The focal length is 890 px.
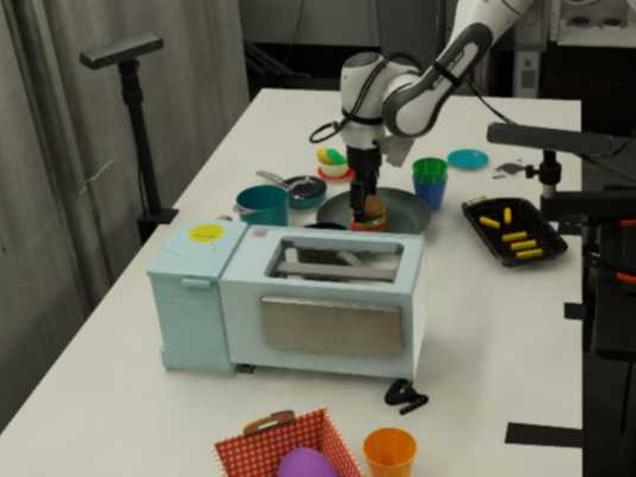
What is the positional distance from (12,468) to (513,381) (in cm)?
82.1

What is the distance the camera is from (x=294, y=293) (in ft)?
4.697

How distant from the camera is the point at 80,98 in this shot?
2.474 meters

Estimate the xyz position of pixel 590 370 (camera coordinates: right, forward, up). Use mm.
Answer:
(798, 2604, -387)

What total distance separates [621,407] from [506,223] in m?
0.859

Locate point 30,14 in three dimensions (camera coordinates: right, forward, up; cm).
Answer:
(-71.3, 224.1, 55.5)

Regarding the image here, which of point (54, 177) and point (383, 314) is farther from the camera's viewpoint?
point (54, 177)

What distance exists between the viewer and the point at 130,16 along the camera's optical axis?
2.672m

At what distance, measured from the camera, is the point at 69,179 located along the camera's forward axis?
2487 mm

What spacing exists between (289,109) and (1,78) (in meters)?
0.769

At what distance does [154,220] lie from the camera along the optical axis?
202.9cm

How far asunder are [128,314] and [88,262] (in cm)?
94.7

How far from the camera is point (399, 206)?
2000mm

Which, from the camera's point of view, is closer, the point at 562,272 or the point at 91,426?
the point at 91,426

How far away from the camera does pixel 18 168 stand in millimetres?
2236

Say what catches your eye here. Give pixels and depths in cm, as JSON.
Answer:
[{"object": "green cup", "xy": [426, 168], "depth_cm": 200.0}, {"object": "blue cup", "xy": [438, 191], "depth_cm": 195.3}, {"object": "small teal plate", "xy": [458, 155], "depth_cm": 220.2}, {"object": "orange cup", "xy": [384, 460], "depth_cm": 134.2}, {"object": "toaster oven", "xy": [205, 308], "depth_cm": 149.4}, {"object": "black baking tray", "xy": [507, 259], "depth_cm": 175.7}]

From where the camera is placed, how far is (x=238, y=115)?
3.500 m

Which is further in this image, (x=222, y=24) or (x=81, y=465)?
(x=222, y=24)
